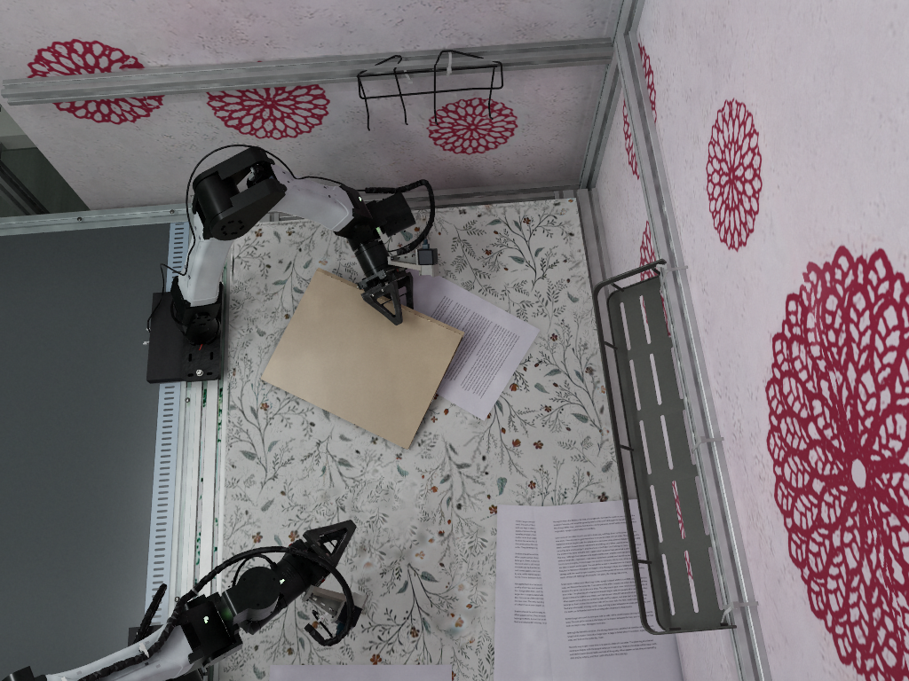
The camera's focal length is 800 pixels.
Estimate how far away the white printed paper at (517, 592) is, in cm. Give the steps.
Actual size ~ 8.0 cm
Edge pixels: (495, 592), (543, 592)
Apparent size = 543 - 495 = 48 px
Depth = focal length * actual size / apparent size = 800 * 8.0 / 48 = 133.3 cm
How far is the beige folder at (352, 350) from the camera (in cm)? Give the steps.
Actual size ~ 31.1 cm
Edge pixels: (290, 320), (436, 391)
Apparent size = sqrt((436 - 290)**2 + (391 - 320)**2) = 162 px
Depth = focal length * actual size / apparent size = 800 * 31.1 / 162 = 153.6 cm
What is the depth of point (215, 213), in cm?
117.6
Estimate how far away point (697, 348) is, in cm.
105.5
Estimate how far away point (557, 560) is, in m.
1.357
